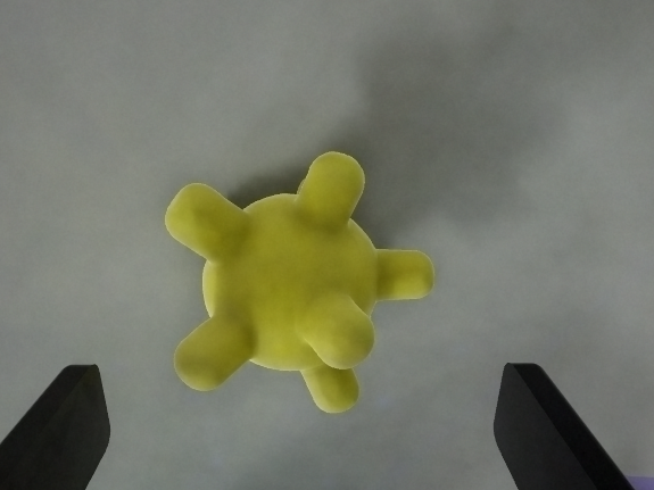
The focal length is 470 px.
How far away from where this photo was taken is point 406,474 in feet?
0.71

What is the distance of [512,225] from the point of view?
6.97 inches

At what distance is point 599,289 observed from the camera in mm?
196

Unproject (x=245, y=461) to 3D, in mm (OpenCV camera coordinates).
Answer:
(-35, 91, 196)

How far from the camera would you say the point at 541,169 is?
171mm

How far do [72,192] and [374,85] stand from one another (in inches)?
3.97

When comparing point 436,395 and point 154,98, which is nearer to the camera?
point 154,98

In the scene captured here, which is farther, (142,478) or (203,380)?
(142,478)

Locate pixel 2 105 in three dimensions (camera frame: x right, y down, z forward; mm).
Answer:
(-93, -40, 132)

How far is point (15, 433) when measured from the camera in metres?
0.08

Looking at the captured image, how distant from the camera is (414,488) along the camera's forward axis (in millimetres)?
220

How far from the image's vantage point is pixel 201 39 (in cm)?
13.5

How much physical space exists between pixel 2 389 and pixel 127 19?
134 mm

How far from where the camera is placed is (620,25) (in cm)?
15.6

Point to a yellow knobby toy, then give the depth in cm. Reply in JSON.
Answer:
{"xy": [301, 250], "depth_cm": 11.1}

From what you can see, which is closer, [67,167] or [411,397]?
[67,167]

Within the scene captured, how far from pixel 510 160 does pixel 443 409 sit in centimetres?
10.9

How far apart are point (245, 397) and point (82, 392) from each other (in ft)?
0.33
